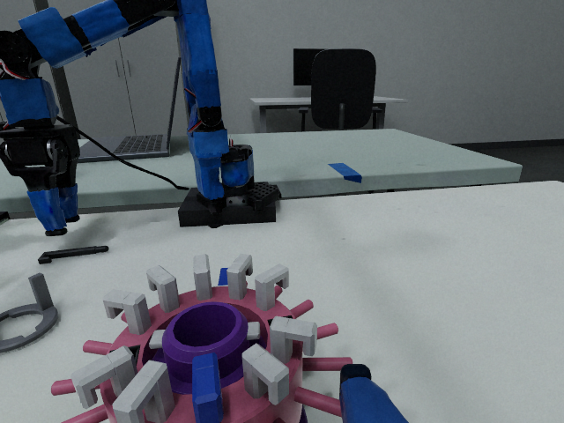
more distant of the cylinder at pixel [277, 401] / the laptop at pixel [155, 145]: the laptop
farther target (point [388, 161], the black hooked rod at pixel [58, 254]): point [388, 161]
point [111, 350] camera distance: 12.7 centimeters
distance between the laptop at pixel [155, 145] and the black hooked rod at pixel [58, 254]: 57.5 centimeters
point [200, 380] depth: 8.9 centimeters
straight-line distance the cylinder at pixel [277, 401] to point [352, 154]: 76.6 centimeters
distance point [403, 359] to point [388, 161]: 58.7 centimeters
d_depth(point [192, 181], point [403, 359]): 40.4 centimeters
